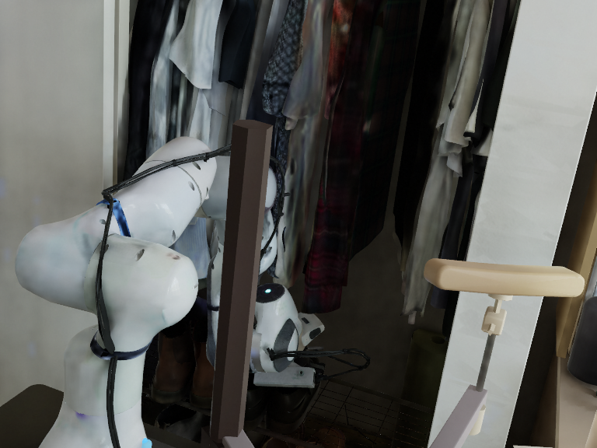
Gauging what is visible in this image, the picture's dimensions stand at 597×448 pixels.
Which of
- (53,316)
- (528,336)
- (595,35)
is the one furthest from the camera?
(53,316)

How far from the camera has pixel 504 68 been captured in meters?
1.22

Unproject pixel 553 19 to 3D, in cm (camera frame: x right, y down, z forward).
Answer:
(36.4, -29.2, 100.7)

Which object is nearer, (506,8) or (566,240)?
(506,8)

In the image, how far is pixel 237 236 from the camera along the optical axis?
1.837 feet

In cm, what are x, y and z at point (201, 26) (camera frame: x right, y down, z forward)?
(-18.9, -38.6, 138.5)

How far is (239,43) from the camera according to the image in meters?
1.41

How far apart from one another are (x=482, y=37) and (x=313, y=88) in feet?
1.06

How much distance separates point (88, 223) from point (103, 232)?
29 mm

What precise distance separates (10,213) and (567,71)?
112.2 centimetres

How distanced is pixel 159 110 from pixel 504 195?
69.0 centimetres

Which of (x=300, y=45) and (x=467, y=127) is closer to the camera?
(x=467, y=127)

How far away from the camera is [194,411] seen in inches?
75.70

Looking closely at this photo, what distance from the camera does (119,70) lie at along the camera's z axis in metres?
1.36

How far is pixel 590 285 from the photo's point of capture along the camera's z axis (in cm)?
156.5

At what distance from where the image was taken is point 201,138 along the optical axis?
1458 mm

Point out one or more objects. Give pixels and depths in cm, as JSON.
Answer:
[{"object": "light grey shirt", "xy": [216, 117], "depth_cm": 147.8}, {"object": "dark blue patterned shirt", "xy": [286, 40], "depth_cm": 134.6}, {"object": "black garment", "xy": [417, 168], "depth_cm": 141.1}, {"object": "shoe rack", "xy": [354, 386], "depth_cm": 184.5}, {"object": "red plaid shirt", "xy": [367, 125], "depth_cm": 152.3}]

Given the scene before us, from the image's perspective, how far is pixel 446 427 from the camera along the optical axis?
0.73 meters
